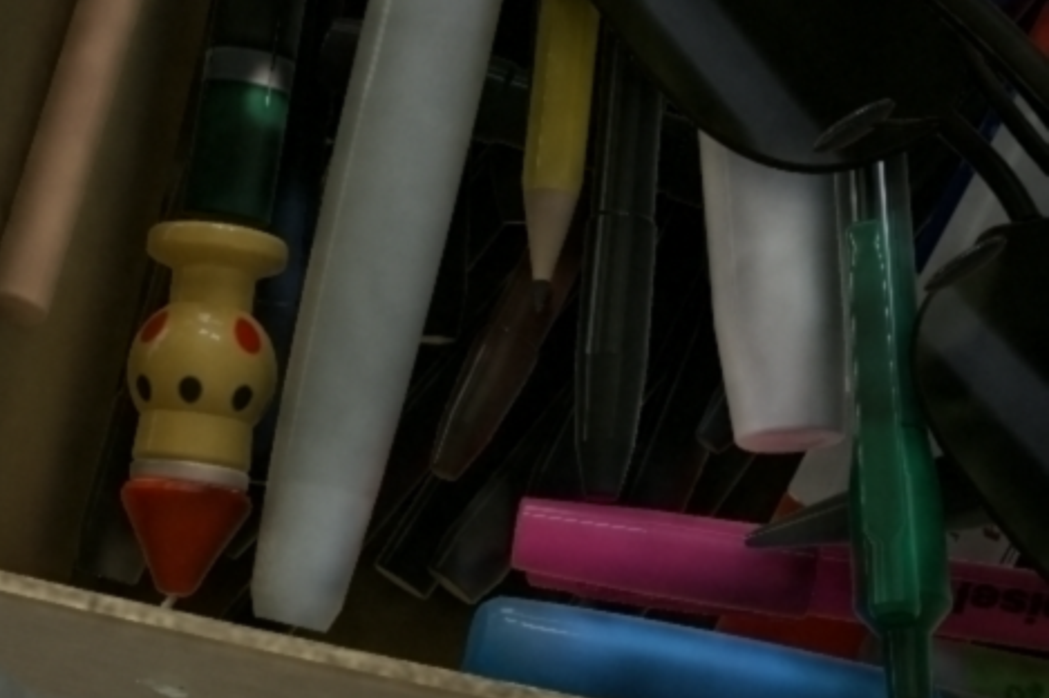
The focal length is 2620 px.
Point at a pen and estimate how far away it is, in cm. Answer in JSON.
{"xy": [193, 372], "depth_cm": 30.4}
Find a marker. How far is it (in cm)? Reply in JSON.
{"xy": [303, 573], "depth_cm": 29.8}
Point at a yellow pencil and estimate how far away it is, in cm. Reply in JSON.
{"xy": [578, 43], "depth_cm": 30.4}
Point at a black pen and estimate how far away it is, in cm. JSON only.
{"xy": [609, 238], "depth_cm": 30.0}
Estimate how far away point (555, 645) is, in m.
0.269
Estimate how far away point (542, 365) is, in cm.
33.7
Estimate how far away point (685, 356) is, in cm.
32.4
